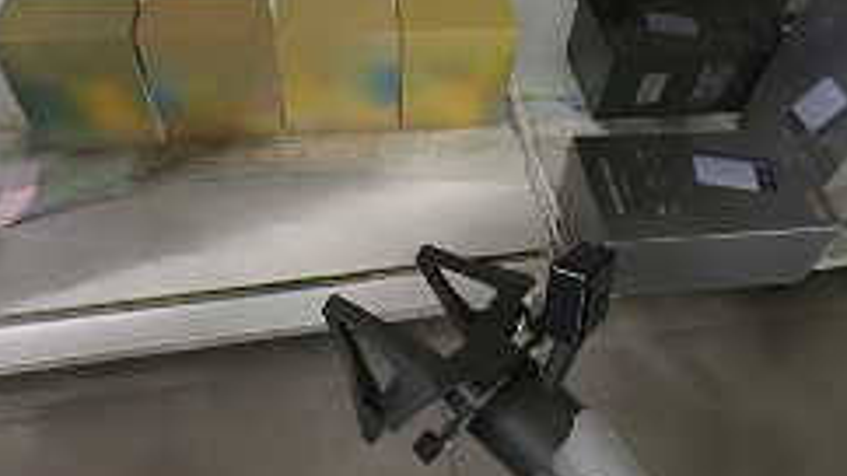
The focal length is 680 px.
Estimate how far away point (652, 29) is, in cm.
61.1
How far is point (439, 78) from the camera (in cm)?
56.4
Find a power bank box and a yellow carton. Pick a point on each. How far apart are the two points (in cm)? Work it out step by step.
Power bank box: pixel (659, 197), depth ≈ 48.5 cm
Yellow carton: pixel (57, 68), depth ≈ 49.2 cm
Difference in the image plane ≈ 44.2 cm
Depth difference = 49.2 - 48.5 = 0.7 cm
Distance = √(difference in the image plane² + depth difference²) = √(44.2² + 0.7²) = 44.2 cm
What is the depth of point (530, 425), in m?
0.363
